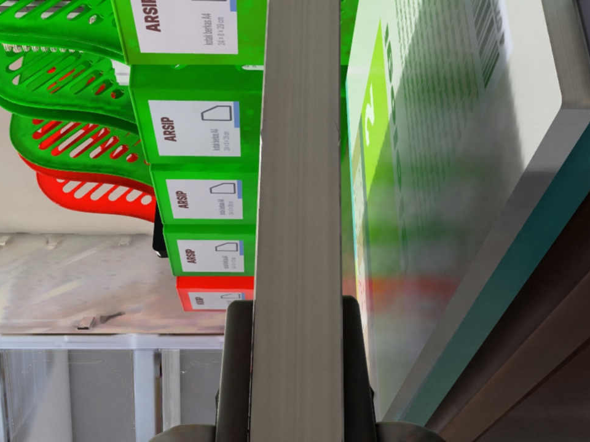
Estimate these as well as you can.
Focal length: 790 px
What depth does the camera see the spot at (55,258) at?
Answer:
42.1 inches
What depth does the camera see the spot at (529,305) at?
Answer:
6.7 inches
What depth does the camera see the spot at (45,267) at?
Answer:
40.9 inches
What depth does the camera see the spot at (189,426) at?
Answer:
4.5 inches
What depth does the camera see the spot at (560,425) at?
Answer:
14.5 inches
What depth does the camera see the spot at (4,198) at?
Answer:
42.2 inches
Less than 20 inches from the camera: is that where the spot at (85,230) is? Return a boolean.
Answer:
false
